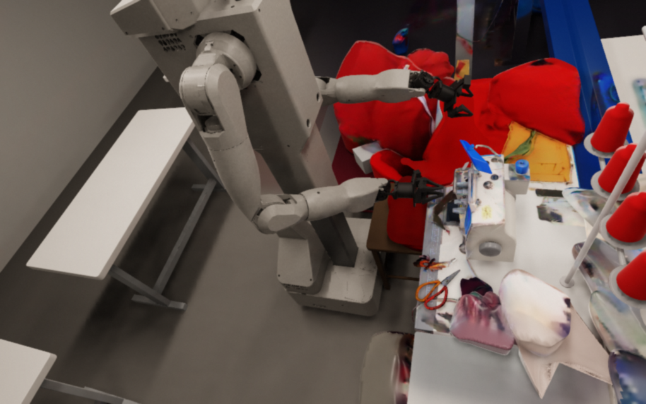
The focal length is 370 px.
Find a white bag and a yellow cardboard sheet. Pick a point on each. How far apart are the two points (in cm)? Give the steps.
White bag: pixel (544, 330), depth ≈ 100.7 cm
Yellow cardboard sheet: pixel (556, 168), depth ≈ 143.0 cm
Offset across the image ≈ 56.1 cm
Depth offset = 143.0 - 100.7 = 42.3 cm
Straight-line distance = √(offset across the image² + depth offset²) = √(56.1² + 42.3²) = 70.3 cm
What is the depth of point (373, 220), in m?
1.81
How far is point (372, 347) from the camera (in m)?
1.58
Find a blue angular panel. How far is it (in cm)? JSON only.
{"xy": [480, 160], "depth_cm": 115.3}
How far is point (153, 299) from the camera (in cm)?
237.1
